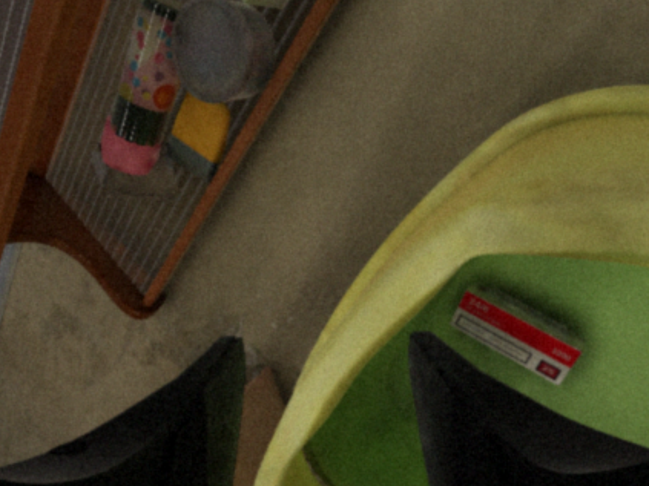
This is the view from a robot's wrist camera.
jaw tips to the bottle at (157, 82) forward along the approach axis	10 inches
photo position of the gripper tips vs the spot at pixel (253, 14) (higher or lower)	lower
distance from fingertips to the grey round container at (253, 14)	10 inches
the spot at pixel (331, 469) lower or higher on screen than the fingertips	lower
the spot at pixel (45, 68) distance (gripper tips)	8 inches
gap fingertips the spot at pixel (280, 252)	11 inches
